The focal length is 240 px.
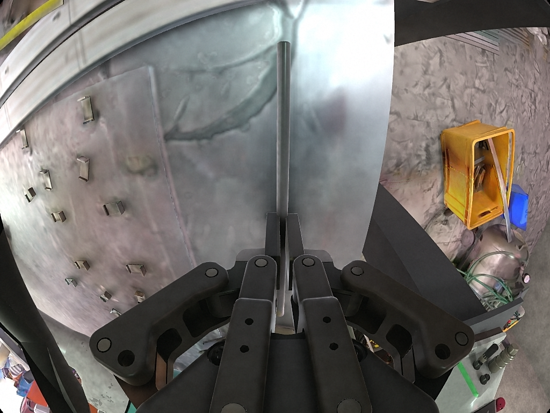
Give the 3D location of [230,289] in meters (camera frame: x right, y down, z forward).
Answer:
(-0.017, 0.031, 0.083)

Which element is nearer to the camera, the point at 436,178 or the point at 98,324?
the point at 98,324

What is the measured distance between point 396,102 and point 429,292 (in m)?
0.84

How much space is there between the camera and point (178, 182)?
0.13 m

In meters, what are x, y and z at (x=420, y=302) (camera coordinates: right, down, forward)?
(0.051, 0.034, 0.067)

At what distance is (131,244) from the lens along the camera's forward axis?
14.9cm

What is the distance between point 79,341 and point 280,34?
1.027ft

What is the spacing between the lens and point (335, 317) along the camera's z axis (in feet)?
0.20

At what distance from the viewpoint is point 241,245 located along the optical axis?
0.490ft

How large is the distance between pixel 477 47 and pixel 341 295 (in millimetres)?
1457

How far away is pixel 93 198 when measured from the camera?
131 mm

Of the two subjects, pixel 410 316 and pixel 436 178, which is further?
pixel 436 178

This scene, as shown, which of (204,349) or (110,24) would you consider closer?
(110,24)

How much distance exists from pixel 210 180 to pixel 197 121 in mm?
33

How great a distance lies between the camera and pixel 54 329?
0.467 feet

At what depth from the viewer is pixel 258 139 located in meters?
0.12

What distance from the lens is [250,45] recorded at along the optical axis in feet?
0.31
